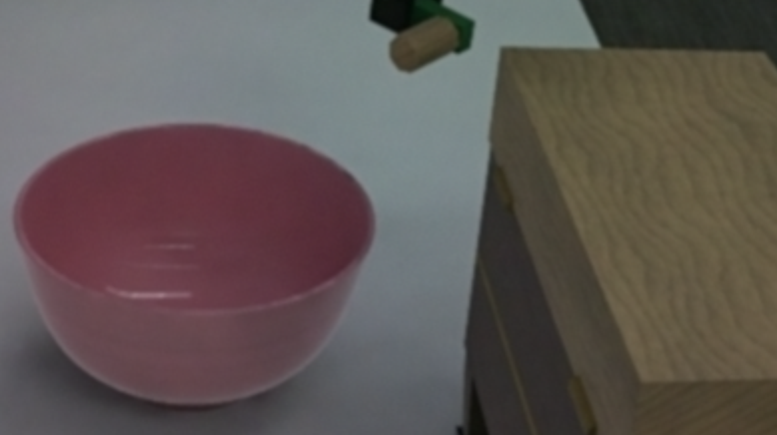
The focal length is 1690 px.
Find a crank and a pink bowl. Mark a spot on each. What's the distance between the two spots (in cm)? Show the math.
Crank: at (454, 34), depth ≈ 72.6 cm
Pink bowl: at (180, 238), depth ≈ 78.0 cm
Gap across the image ≈ 15.7 cm
Depth gap = 78.0 - 72.6 = 5.4 cm
Straight-line distance = sqrt(gap across the image^2 + depth gap^2) = sqrt(15.7^2 + 5.4^2) = 16.6 cm
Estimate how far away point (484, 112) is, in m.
0.993
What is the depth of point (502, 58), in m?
0.621
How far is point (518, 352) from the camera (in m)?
0.595
